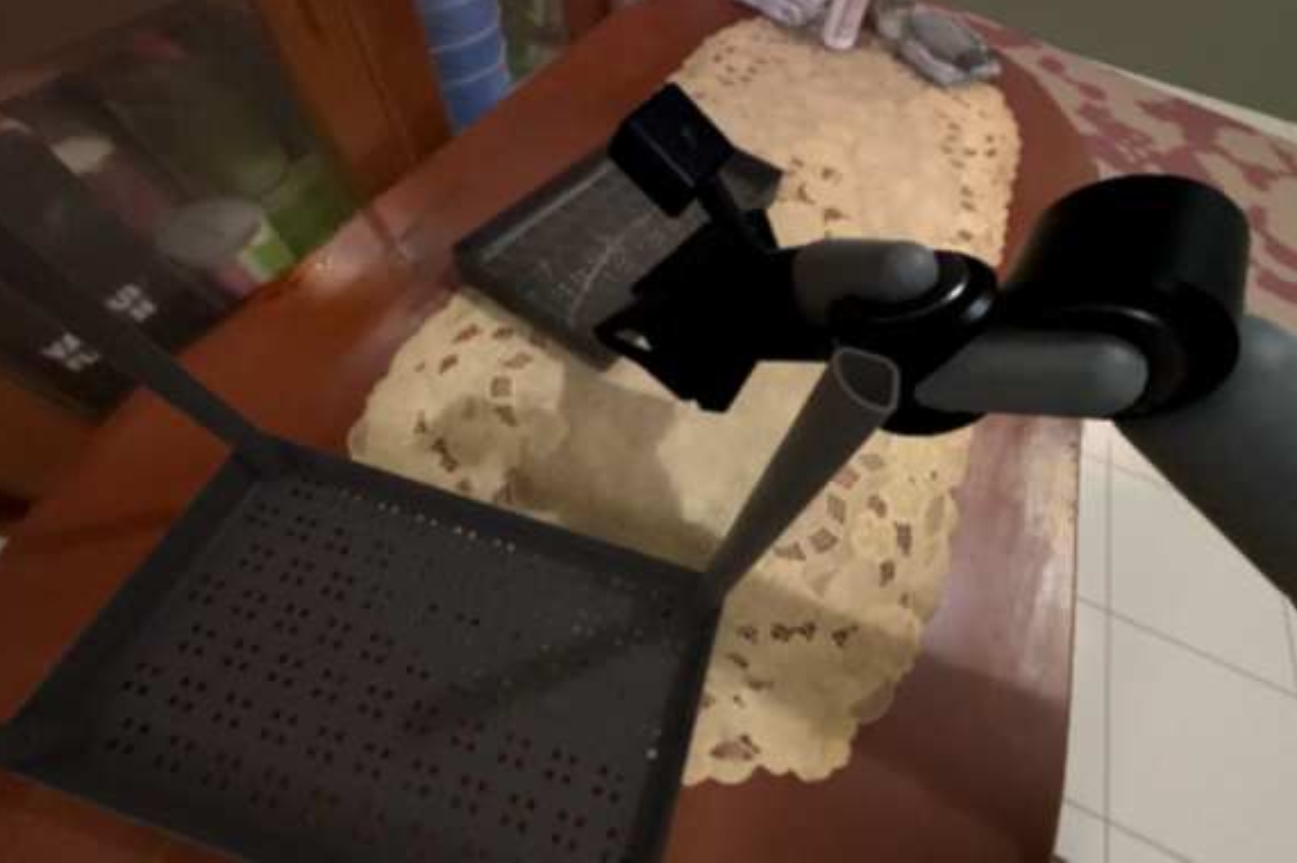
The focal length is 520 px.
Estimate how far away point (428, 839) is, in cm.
23.6
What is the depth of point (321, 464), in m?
0.312
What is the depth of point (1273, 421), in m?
0.157
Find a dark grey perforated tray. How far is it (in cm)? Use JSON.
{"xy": [87, 766], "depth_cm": 23.5}
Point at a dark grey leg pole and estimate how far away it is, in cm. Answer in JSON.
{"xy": [823, 453], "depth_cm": 11.7}
